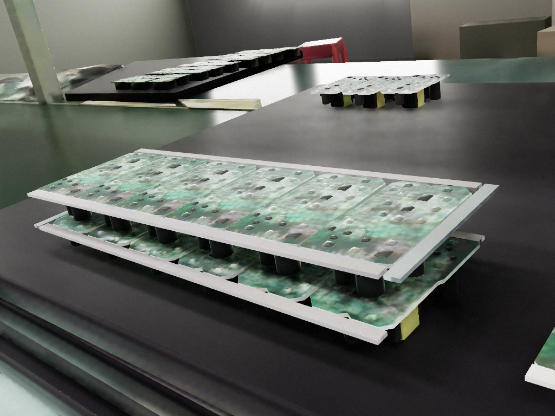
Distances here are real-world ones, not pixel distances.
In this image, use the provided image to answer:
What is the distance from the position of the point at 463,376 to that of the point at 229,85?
91.0 centimetres

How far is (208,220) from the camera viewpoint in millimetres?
193

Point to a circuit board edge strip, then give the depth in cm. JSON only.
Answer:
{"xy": [190, 229], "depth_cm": 18.8}

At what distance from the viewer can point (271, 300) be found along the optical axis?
171mm

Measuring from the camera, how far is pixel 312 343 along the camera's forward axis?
17.4 centimetres

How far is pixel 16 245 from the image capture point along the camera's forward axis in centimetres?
28.9

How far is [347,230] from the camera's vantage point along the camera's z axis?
0.553 ft

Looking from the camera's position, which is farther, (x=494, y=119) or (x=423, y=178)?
(x=494, y=119)

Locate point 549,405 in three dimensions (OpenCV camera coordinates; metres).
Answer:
(0.064, 0.047, 0.136)

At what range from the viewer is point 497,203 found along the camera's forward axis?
244 mm

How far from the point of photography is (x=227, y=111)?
80.5 centimetres

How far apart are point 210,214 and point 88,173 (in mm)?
102

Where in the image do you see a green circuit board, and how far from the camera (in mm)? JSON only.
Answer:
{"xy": [115, 168], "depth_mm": 272}

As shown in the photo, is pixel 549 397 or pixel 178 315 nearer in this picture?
pixel 549 397

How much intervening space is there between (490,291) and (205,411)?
0.317 ft

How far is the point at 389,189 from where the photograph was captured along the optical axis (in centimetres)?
19.2

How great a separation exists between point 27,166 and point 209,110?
264 mm

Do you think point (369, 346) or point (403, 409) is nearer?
point (403, 409)

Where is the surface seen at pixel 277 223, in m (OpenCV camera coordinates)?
(0.000, 0.005, 0.181)
